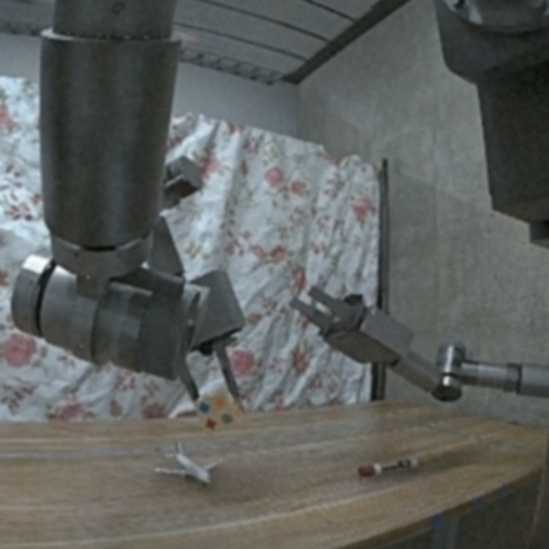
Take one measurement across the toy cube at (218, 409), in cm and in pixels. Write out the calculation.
True span ≈ 6.2 cm
Edge pixels: (200, 417), (241, 401)
Apparent span = √((241 − 200)² + (417 − 401)²) = 44 px
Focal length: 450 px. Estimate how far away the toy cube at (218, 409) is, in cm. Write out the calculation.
Distance = focal length × true span ÷ apparent span = 450 × 6.2 ÷ 44 = 63.4 cm
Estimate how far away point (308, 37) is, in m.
1.75
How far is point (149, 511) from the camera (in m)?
0.55
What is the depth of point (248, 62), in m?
2.00
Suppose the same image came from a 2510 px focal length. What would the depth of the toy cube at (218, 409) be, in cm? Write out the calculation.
Distance = focal length × true span ÷ apparent span = 2510 × 6.2 ÷ 44 = 353.7 cm
